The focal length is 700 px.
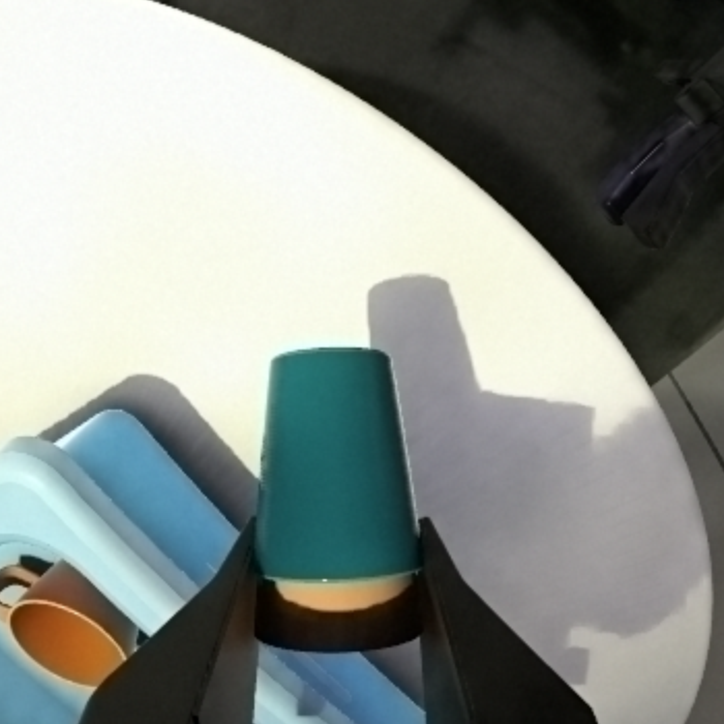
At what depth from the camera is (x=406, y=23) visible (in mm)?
1171

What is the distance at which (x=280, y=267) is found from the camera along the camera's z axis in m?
0.270

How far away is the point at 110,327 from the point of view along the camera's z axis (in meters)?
0.290

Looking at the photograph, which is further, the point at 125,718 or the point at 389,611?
the point at 389,611

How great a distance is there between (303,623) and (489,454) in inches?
6.68

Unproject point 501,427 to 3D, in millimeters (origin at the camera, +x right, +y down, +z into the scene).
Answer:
(59, 28, 294)

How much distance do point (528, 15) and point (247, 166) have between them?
110.4cm

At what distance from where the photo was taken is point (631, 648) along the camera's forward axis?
1.161 ft

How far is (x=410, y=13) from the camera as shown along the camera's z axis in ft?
3.811

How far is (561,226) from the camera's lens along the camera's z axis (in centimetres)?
131.9

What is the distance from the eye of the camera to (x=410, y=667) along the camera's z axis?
371 mm

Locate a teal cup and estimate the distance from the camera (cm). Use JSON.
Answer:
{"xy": [352, 427], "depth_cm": 15.5}

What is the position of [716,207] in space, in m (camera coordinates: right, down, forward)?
(0.718, -0.296, 1.268)

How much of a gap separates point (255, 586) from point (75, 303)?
17.7cm

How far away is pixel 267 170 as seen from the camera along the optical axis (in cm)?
25.3

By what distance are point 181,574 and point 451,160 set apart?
1.165 meters
